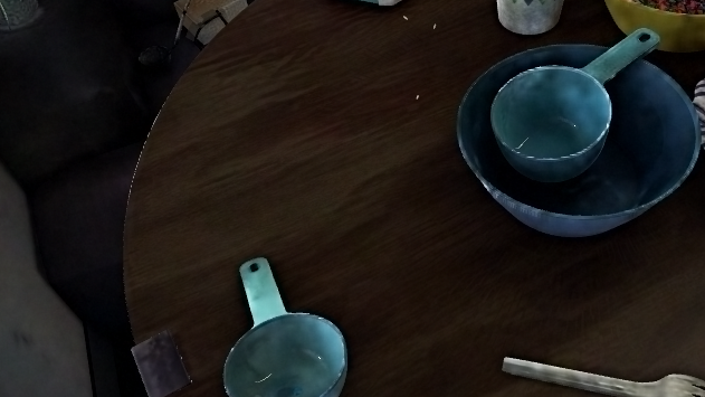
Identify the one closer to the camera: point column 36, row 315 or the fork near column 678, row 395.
the fork near column 678, row 395
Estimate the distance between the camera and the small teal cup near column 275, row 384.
497 millimetres
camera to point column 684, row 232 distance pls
528 millimetres
